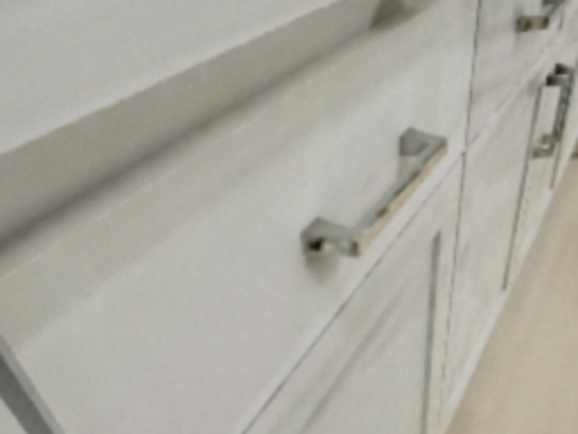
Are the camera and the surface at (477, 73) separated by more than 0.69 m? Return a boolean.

false

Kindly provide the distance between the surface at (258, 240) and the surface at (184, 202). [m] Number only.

0.058

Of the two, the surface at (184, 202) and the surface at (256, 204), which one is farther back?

surface at (256, 204)

